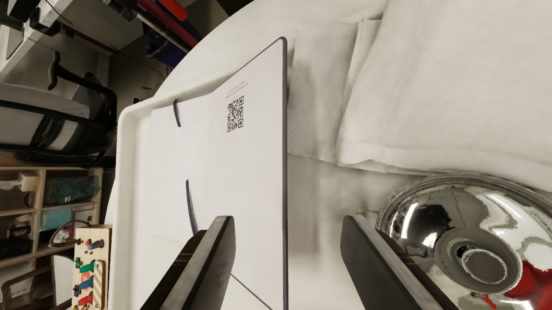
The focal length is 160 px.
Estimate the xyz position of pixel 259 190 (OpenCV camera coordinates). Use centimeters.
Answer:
(-1.4, 3.0, 13.8)

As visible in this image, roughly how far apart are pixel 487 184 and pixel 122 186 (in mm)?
467

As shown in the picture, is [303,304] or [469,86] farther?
[303,304]

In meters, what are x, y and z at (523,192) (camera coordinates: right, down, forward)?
(0.143, 0.022, 0.095)

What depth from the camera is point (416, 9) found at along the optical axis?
12.4 cm

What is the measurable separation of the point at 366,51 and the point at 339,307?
0.247 m

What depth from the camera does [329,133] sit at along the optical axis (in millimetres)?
176

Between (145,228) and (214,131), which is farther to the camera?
(145,228)

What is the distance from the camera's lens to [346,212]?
0.545 ft

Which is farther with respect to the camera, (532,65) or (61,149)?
(61,149)

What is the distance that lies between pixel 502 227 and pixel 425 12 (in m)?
0.154

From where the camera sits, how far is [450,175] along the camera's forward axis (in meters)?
0.107

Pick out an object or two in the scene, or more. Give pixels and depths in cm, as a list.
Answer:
- open book (228, 145): 18.1 cm
- steel pot (539, 198): 9.1 cm
- desk chair (21, 135): 93.2 cm

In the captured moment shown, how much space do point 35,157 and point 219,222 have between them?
1.898 meters

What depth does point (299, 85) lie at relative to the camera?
18.9cm

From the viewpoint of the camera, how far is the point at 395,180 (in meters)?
0.151

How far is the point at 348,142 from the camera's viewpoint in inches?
5.72

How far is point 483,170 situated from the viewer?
107mm
